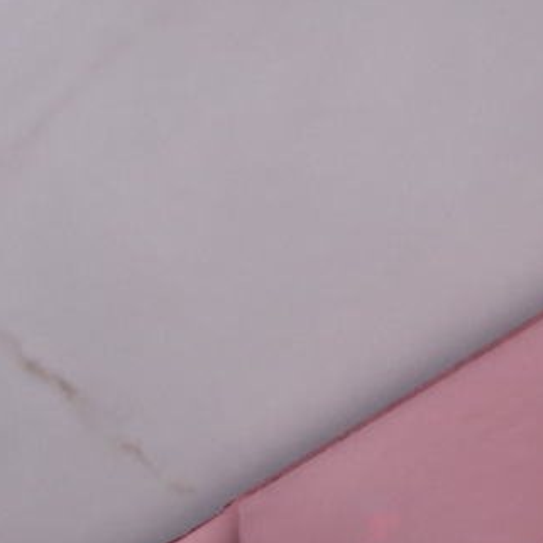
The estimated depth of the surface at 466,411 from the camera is 9.7 cm.
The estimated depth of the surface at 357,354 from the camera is 11.0 cm.
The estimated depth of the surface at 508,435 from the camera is 8.8 cm.
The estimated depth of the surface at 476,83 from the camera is 10.4 cm.
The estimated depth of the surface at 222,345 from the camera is 10.7 cm.
